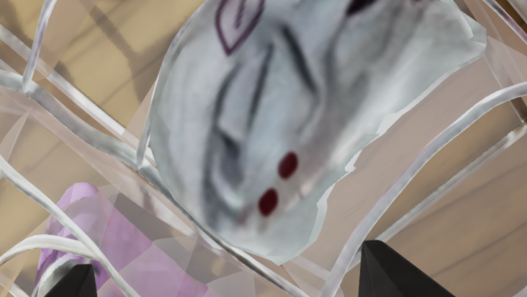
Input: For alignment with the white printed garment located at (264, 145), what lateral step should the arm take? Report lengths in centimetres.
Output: 0.9 cm to the right.
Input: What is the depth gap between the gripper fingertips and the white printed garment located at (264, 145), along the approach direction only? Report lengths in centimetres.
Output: 3.4 cm.
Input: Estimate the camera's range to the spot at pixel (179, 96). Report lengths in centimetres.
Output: 13.9 cm.
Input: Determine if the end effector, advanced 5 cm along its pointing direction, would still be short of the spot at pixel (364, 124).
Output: No.
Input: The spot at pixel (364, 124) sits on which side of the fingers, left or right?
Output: Right.
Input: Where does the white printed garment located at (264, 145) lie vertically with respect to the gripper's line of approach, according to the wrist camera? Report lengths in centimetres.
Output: 0.6 cm up.
